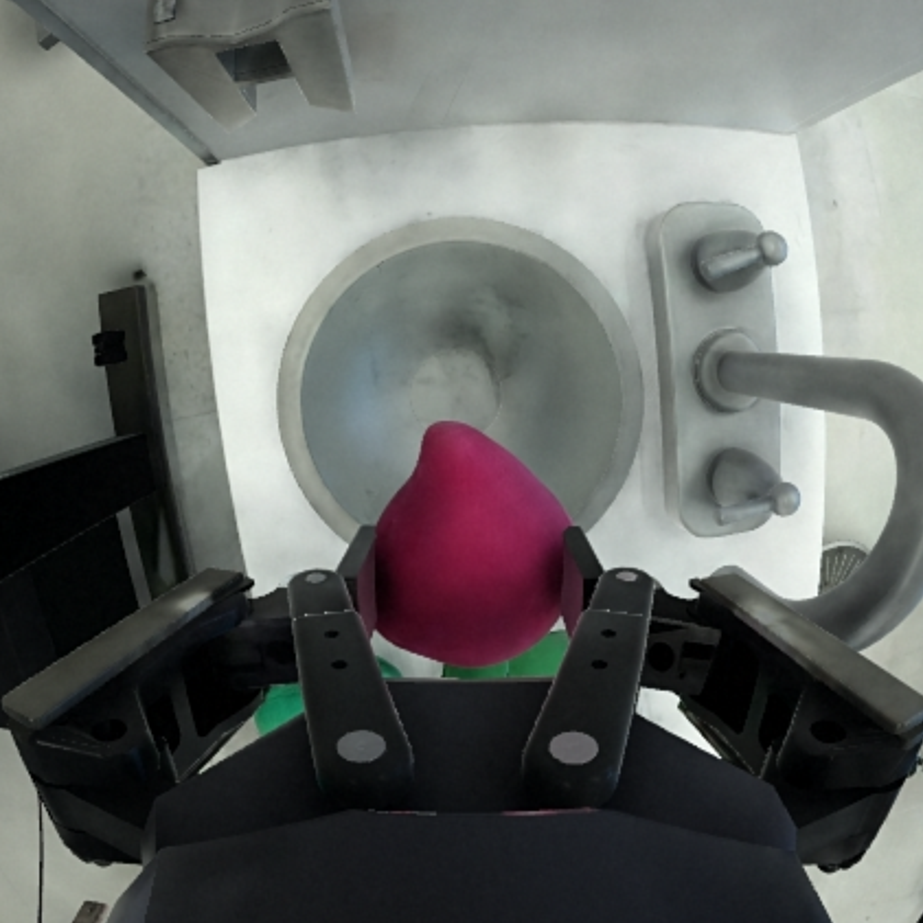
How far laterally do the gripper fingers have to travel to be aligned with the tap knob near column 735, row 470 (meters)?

About 0.114 meters right, I think.

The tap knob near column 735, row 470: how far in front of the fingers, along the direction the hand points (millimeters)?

Still 77 millimeters.

